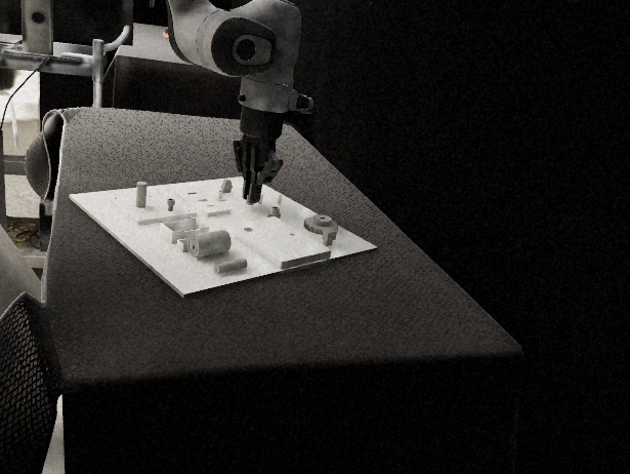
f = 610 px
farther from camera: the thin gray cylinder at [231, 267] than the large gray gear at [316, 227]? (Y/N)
N
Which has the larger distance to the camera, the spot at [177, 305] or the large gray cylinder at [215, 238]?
the large gray cylinder at [215, 238]
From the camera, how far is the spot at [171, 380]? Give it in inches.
25.7 inches
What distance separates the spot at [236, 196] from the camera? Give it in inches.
46.3 inches
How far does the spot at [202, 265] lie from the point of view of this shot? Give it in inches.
35.0 inches
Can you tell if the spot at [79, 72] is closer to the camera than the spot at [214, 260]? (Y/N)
N
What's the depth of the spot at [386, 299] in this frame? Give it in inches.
35.2 inches
